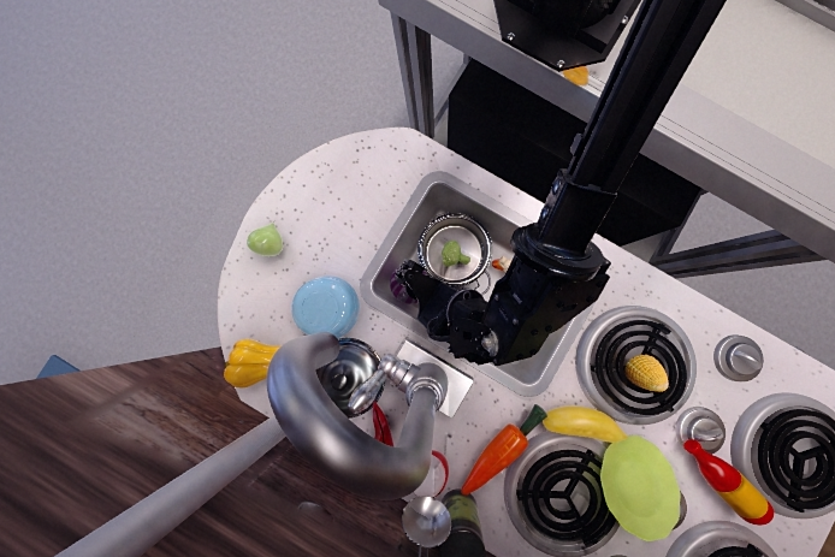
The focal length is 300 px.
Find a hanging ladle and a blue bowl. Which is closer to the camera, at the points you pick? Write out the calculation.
Hanging ladle: at (422, 529), depth ≈ 27.9 cm
Blue bowl: at (320, 296), depth ≈ 33.7 cm
Depths: 27.9 < 33.7
Closer: hanging ladle
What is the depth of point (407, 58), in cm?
49.8
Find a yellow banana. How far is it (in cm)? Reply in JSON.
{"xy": [568, 414], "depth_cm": 32.9}
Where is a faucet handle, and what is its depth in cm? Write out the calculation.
Location: (366, 395)
Edges: (353, 413), (401, 359)
Apparent size = √((401 − 353)² + (413 − 359)²) = 72 px
Physical size ≈ 6.8 cm
Distance from the camera = focal length × physical size / apparent size = 300 × 6.8 / 72 = 28.3 cm
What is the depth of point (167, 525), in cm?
17.3
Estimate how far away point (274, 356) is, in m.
0.148
